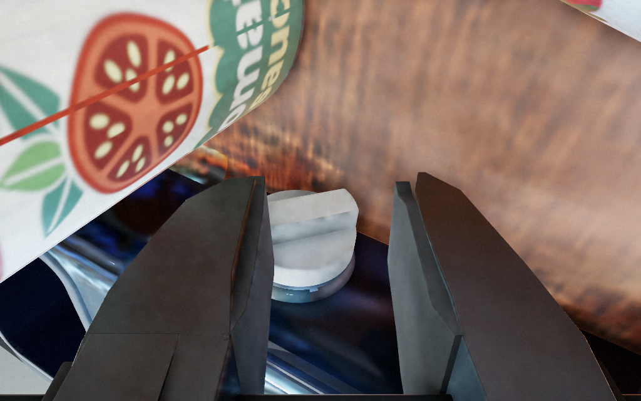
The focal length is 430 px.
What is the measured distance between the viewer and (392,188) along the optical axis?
106mm

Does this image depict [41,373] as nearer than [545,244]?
No

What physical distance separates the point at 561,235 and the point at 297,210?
0.188ft

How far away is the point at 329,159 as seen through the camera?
0.111 m

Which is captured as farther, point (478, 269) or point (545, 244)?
point (545, 244)

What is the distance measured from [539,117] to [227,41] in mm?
58

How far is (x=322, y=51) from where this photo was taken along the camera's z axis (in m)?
0.095

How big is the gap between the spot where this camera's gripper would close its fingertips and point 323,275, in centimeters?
1.4

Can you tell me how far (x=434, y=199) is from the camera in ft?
0.242

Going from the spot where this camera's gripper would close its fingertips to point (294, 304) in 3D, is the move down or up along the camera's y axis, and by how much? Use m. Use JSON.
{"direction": "down", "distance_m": 0.018}

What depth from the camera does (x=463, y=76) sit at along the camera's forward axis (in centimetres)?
8.3

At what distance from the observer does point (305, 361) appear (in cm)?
9.2

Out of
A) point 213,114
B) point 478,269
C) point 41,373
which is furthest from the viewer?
point 41,373

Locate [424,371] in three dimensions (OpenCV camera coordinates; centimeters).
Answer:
(1.4, 2.4, 6.0)

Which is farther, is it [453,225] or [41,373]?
[41,373]

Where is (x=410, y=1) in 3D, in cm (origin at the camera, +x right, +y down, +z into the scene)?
(1.7, -3.7, 8.0)

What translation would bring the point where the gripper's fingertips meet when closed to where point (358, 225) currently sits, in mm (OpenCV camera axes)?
(8, 1, 31)

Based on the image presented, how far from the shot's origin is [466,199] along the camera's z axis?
74 mm

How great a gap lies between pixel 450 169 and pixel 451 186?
2.0 cm

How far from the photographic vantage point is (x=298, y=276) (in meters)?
0.095

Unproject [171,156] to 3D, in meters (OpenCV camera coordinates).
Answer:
(-0.026, -0.008, 0.077)

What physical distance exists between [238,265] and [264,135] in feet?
0.200

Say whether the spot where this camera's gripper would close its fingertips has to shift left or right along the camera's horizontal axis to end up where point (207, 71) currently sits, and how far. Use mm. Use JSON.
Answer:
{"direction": "left", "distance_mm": 21}

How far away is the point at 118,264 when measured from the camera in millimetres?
111

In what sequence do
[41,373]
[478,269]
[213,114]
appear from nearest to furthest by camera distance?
[478,269] < [213,114] < [41,373]

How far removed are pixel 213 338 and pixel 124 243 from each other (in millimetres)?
74
